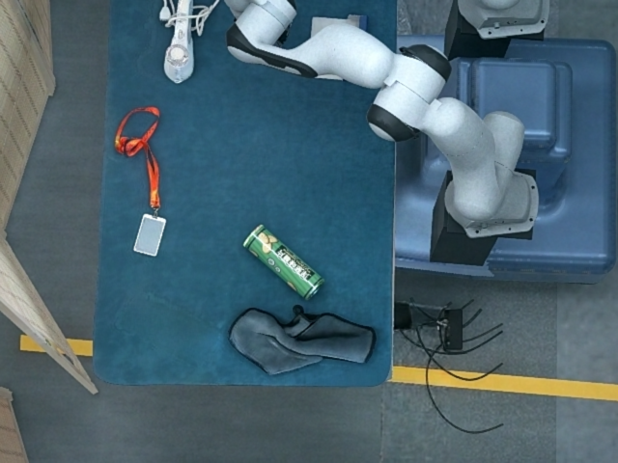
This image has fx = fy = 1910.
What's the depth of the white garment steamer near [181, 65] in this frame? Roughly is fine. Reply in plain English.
I'd estimate 4.5 meters.
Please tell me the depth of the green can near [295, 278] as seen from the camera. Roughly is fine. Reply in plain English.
I'd estimate 4.5 meters.
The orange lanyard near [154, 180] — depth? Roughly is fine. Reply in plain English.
Estimated at 4.6 meters.
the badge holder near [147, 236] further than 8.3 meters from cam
No
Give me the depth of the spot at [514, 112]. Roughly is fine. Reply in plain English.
Somewhere near 4.6 meters.
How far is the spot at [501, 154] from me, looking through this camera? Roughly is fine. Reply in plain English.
It's about 4.2 meters away.
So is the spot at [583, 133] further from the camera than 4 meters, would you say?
Yes
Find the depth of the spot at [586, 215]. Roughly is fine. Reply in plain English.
Close to 5.0 meters.
